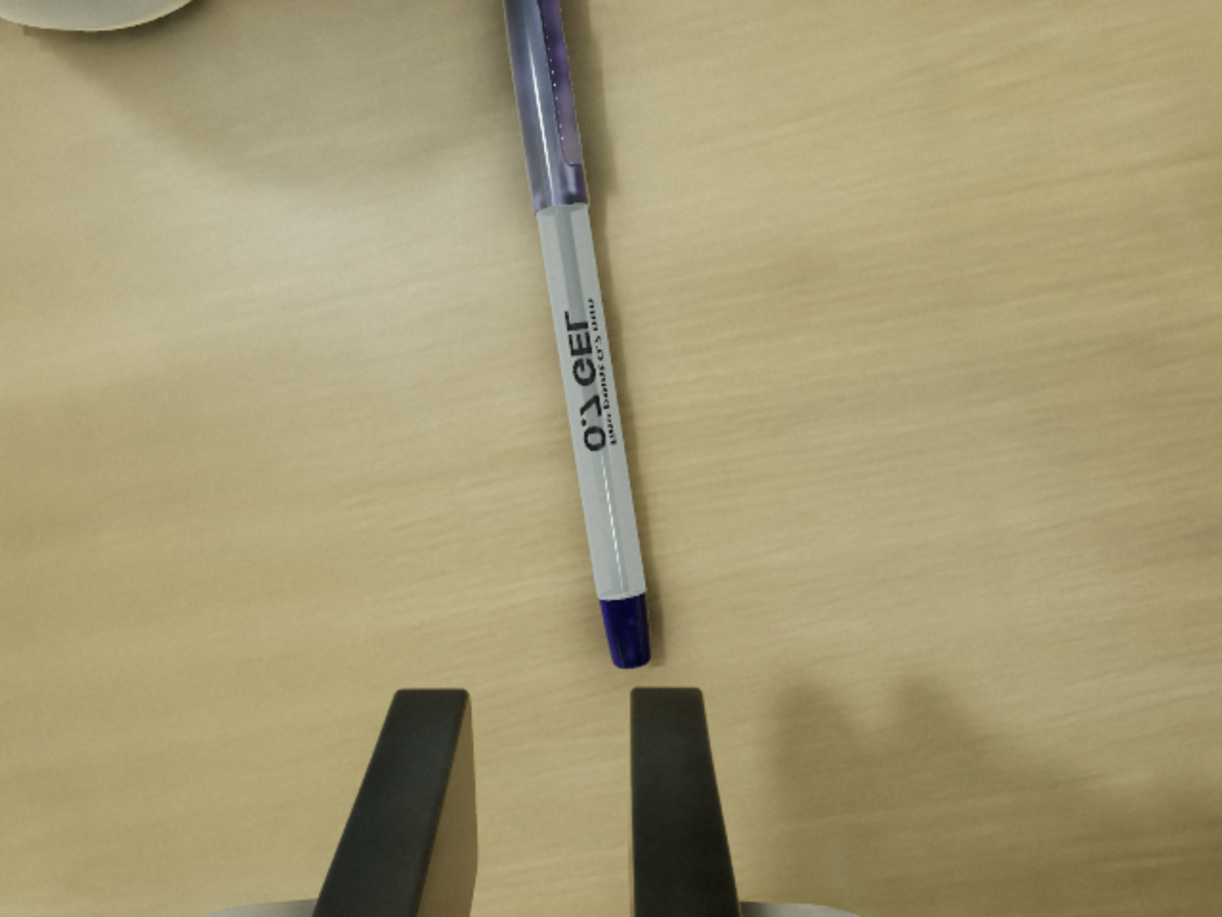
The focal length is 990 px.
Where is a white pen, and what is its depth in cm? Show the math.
Position in the image: (589, 335)
Edge pixels: (561, 206), (634, 668)
Size in the image = √((634 − 561)² + (668 − 206)²) = 468 px
Real size ≈ 8.9 cm
Depth = focal length × real size ÷ size in the image = 990 × 8.9 ÷ 468 = 18.8 cm
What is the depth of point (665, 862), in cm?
7.2
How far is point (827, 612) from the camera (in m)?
0.20
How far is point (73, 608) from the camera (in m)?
0.21
